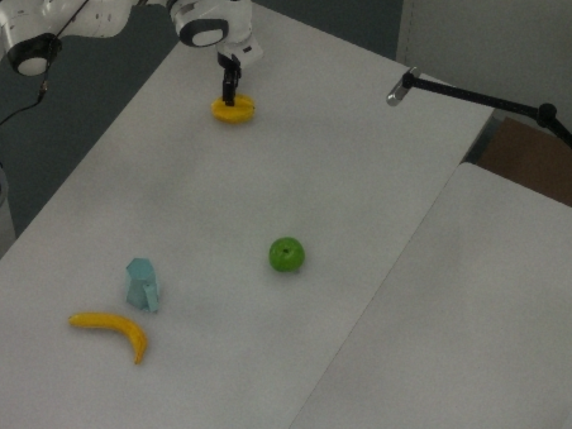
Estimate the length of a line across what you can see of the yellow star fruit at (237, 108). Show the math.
Real size ≈ 10.7 cm
Edges: (211, 108), (254, 108)
Size in the image = 254 − 211 = 43 px
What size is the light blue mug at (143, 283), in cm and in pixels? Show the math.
Real size ≈ 12.5 cm
Edges: (143, 258), (143, 310)
Size in the image = 310 − 258 = 52 px
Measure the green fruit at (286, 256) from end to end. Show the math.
Real size ≈ 8.1 cm
Edges: (286, 236), (286, 272)
Size in the image = 272 − 236 = 36 px
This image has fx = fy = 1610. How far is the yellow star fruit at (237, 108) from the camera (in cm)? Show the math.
Depth = focal length × real size / size in the image = 1610 × 10.7 / 43 = 400.6 cm
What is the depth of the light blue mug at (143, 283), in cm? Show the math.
Depth = focal length × real size / size in the image = 1610 × 12.5 / 52 = 387.0 cm
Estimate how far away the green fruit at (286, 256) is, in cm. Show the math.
Depth = focal length × real size / size in the image = 1610 × 8.1 / 36 = 362.2 cm
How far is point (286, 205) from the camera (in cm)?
384.8
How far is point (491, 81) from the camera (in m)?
4.74
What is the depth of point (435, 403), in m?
3.53
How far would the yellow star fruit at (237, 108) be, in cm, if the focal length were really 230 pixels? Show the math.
Depth = focal length × real size / size in the image = 230 × 10.7 / 43 = 57.2 cm
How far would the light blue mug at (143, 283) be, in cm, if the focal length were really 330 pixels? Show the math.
Depth = focal length × real size / size in the image = 330 × 12.5 / 52 = 79.3 cm
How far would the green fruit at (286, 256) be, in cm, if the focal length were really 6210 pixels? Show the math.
Depth = focal length × real size / size in the image = 6210 × 8.1 / 36 = 1397.2 cm
